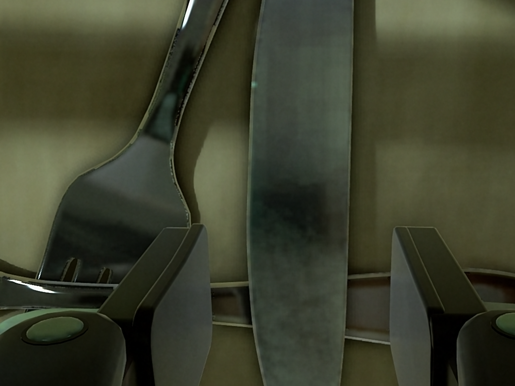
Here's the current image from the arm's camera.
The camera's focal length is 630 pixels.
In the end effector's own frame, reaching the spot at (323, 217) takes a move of 0.5 cm right, 0.5 cm up and 2.7 cm forward.
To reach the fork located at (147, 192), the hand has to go left.
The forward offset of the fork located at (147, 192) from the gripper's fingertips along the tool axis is 3.1 cm.
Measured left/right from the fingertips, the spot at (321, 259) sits 0.4 cm right.
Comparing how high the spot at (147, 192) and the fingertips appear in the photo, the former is higher.
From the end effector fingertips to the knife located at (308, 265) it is 2.7 cm.
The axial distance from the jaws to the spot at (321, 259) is 2.7 cm.
